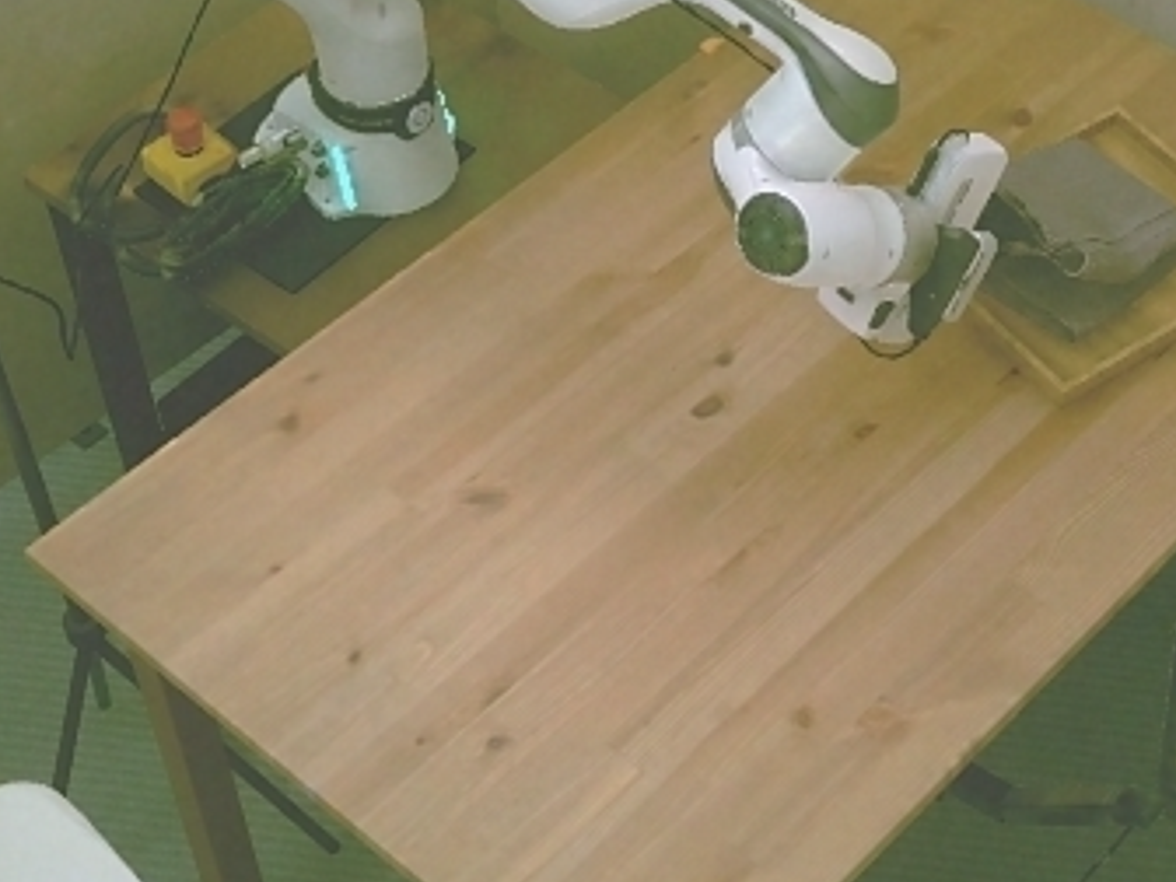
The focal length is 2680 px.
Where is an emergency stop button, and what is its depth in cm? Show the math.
Pixel: (197, 145)
Opposite edges: (154, 195), (216, 133)
Span in the image = √((216 − 154)² + (195 − 133)²) = 88 px
True span ≈ 9.3 cm
Distance = focal length × true span / span in the image = 2680 × 9.3 / 88 = 283.2 cm
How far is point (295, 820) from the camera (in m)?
2.90
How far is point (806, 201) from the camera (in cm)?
217.3
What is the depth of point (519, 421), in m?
2.40
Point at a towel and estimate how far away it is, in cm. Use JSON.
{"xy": [1065, 236], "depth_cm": 243.9}
